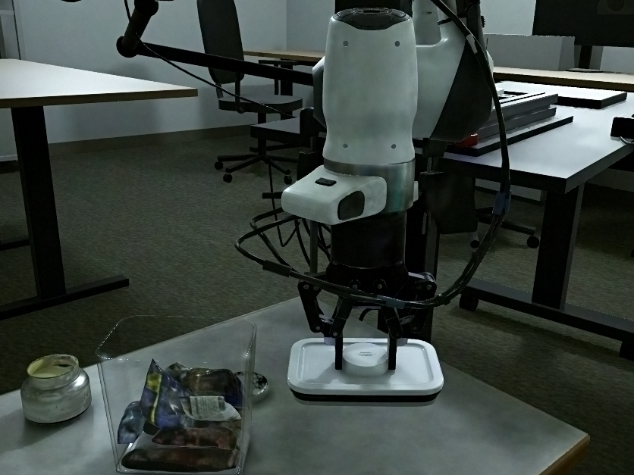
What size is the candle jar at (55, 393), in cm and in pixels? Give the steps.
Physical size ≈ 9.0 cm
Opposite edges: (50, 355), (60, 423)
Apparent size = √((60 - 50)² + (423 - 355)²) = 69 px
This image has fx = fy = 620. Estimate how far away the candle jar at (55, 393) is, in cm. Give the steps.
Depth = focal length × physical size / apparent size = 620 × 9.0 / 69 = 80.9 cm
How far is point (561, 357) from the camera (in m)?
1.86
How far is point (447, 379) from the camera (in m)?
0.89
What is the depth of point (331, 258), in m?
0.62
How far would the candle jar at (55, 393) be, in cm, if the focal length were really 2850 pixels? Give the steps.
Depth = focal length × physical size / apparent size = 2850 × 9.0 / 69 = 371.7 cm
